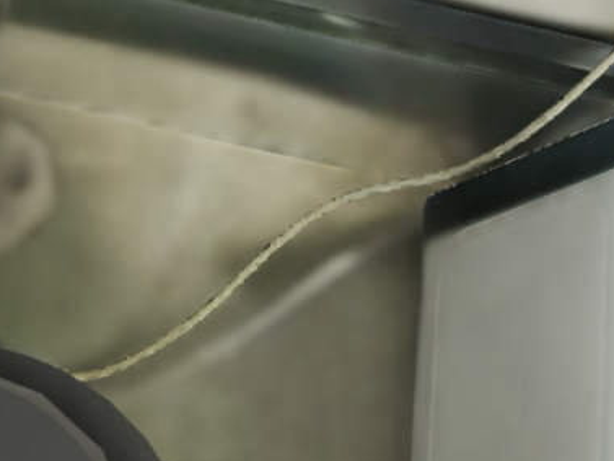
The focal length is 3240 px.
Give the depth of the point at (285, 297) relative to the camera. Roughly 41.8 inches.
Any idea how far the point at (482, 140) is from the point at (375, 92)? Roughly 1.6 inches.
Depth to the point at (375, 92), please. Roughly 42.8 inches.
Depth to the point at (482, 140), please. Roughly 42.8 inches.
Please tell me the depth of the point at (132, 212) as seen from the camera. Roughly 42.0 inches.
